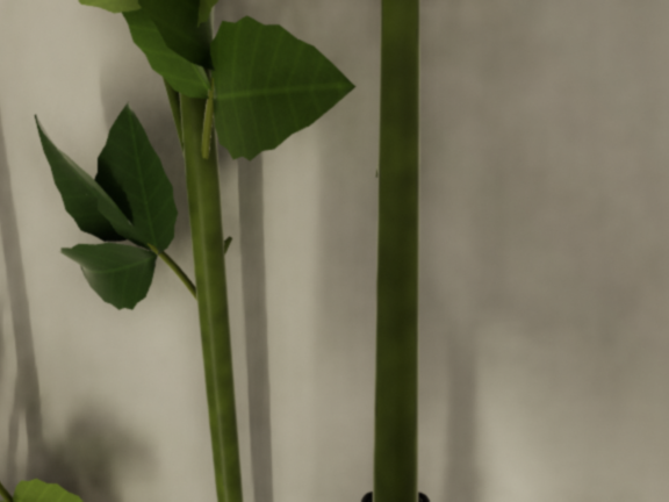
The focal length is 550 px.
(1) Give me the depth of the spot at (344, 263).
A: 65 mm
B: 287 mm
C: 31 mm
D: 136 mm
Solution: D
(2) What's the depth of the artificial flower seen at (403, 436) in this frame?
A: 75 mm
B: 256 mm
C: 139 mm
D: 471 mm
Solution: A
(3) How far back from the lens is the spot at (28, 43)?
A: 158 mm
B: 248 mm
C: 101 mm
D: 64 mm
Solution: A
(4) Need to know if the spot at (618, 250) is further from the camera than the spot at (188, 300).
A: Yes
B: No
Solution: B
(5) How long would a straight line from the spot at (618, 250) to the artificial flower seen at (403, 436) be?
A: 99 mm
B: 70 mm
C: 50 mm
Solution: B
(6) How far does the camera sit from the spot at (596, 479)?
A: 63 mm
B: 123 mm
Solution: B
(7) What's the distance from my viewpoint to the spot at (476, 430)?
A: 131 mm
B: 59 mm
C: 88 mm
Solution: A
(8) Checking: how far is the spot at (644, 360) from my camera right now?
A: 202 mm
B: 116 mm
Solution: B
